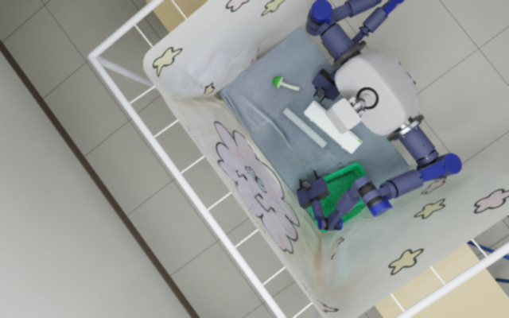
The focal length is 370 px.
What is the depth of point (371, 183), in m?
1.368
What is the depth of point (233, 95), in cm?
211.3
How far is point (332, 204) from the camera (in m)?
2.055
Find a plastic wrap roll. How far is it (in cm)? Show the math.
Position in the image: (306, 130)
Opposite edges: (284, 109), (325, 145)
Span in the image = sqrt((325 - 284)^2 + (145 - 109)^2) = 55 px
True span ≈ 29.8 cm
Distance = focal length * true span / span in the image = 370 * 29.8 / 55 = 200.5 cm
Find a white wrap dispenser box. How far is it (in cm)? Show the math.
Position in the image: (319, 112)
Opposite edges: (307, 106), (357, 148)
Span in the image = sqrt((357 - 307)^2 + (148 - 106)^2) = 65 px
True span ≈ 34.4 cm
Distance = focal length * true span / span in the image = 370 * 34.4 / 65 = 195.8 cm
